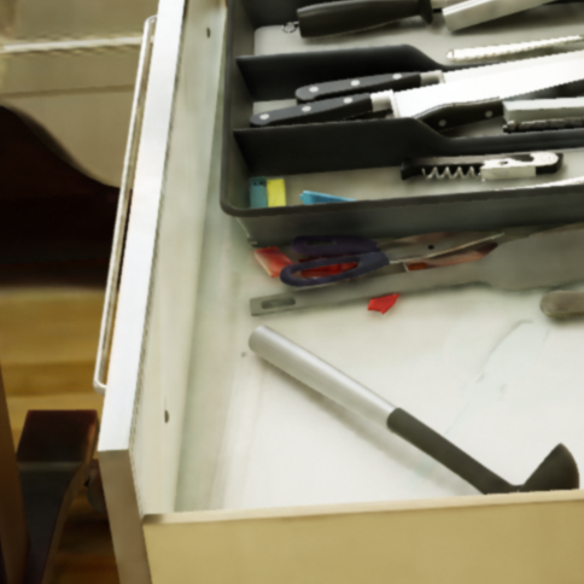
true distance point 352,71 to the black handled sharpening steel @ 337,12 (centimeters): 8
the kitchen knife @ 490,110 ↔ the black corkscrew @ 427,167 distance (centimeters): 8
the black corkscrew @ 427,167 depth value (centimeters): 236
